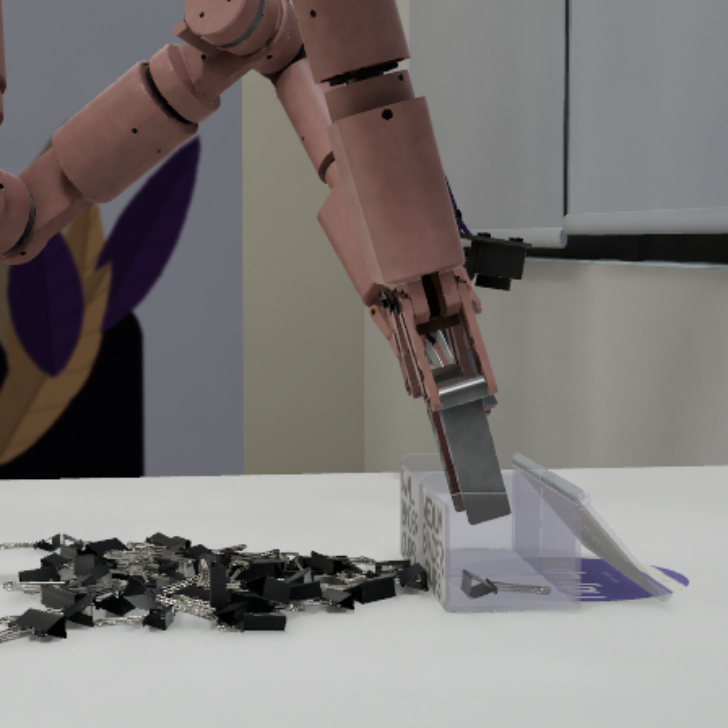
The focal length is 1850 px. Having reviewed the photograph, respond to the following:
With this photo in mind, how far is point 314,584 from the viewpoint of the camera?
0.889 metres

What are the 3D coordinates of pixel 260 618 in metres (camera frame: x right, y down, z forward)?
(-0.047, 0.115, 0.838)

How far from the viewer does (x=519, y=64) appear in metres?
2.678

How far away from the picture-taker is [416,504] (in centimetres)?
97.4

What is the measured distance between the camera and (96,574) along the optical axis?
935 millimetres

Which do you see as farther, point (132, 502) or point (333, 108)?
point (132, 502)

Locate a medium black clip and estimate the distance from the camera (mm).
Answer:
[49, 626], 817 mm

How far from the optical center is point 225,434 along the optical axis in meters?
2.305

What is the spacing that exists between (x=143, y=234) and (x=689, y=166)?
684 millimetres

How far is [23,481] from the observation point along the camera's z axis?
1359 millimetres

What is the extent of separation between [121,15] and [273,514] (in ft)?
3.912

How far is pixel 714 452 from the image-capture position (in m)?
1.983

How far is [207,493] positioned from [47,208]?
0.885ft

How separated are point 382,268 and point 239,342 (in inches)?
56.92

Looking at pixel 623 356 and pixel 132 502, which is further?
pixel 623 356

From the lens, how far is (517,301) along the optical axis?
9.187 feet

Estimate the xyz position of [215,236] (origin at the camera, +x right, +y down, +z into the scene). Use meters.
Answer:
(-0.184, -0.158, 2.286)

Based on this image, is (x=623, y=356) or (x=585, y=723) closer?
(x=585, y=723)
